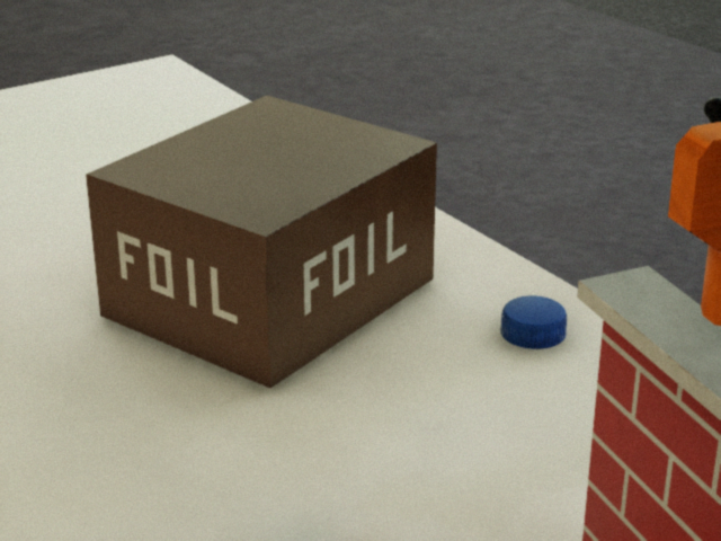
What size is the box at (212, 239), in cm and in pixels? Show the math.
Physical size ≈ 16.6 cm
Edges: (92, 236), (433, 246)
Size in pixels = √((433 − 92)² + (246 − 236)²) = 341 px
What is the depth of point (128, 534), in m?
0.52
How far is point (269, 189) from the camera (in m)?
0.61
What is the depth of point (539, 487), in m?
0.54
